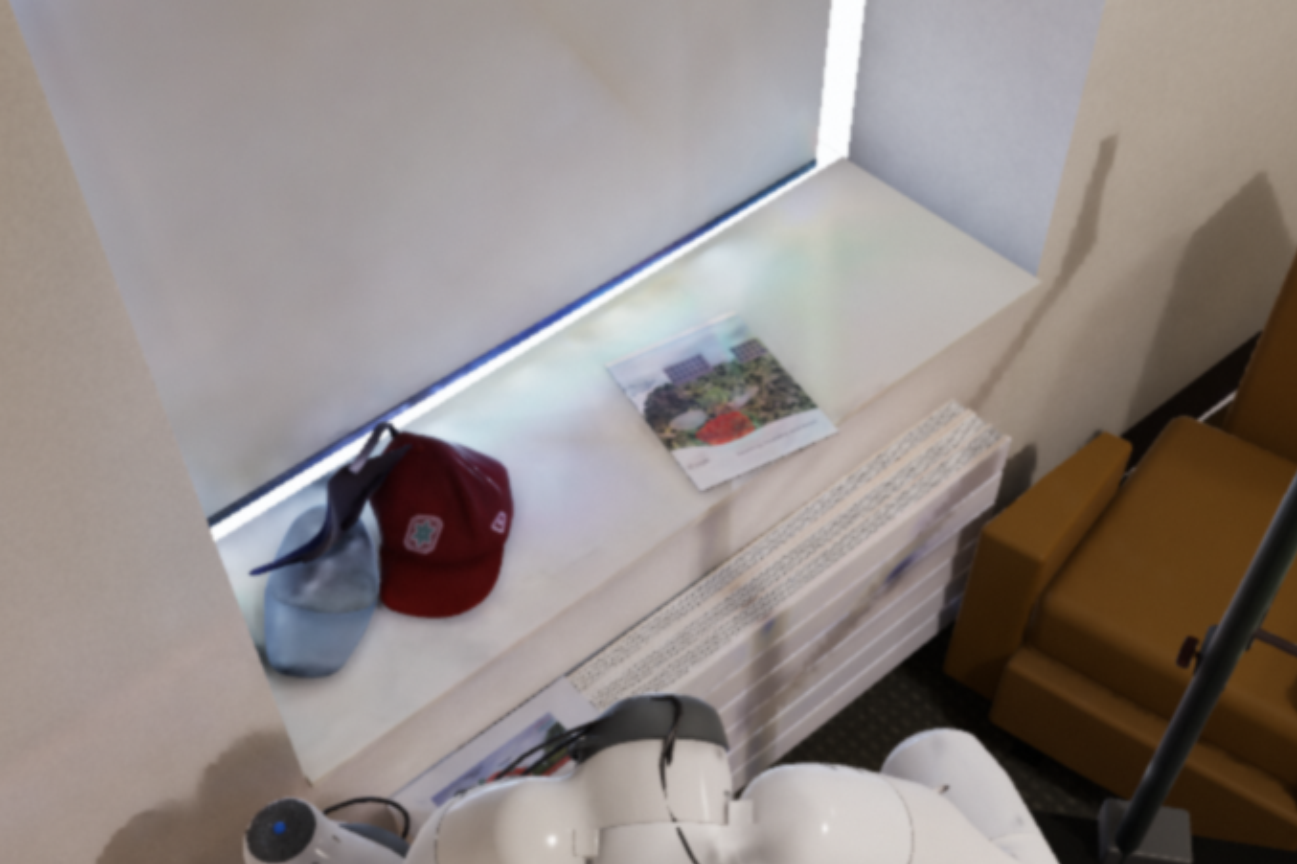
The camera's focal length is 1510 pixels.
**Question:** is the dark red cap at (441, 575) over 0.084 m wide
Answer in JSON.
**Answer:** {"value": true}

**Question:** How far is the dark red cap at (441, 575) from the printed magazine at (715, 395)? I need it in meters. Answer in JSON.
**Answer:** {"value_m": 0.49}

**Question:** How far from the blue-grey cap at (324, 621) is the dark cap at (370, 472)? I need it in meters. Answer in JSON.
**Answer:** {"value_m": 0.21}

